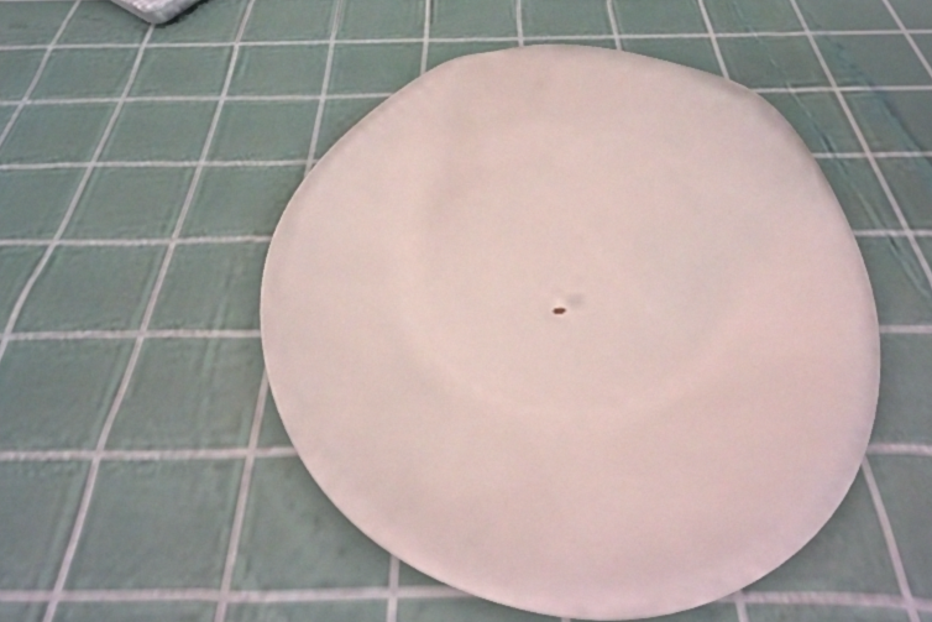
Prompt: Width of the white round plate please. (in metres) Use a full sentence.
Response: The width of the white round plate is about 0.192 m.

